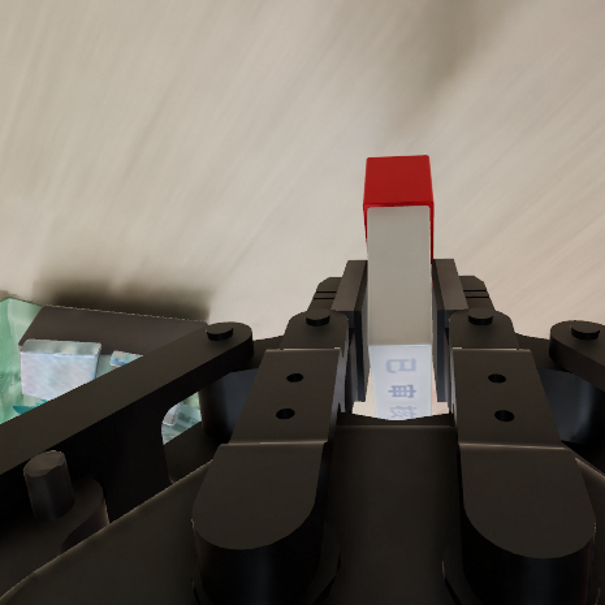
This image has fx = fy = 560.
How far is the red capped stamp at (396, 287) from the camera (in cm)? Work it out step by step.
True size ≈ 1.4 cm
Endpoints: (368, 287), (431, 287)
Size in pixels = 431 − 368 = 63 px
Distance = focal length × true size ÷ size in pixels = 560 × 1.4 ÷ 63 = 12.4 cm
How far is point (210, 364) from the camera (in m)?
0.10
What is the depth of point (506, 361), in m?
0.08
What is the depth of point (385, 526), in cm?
6.2
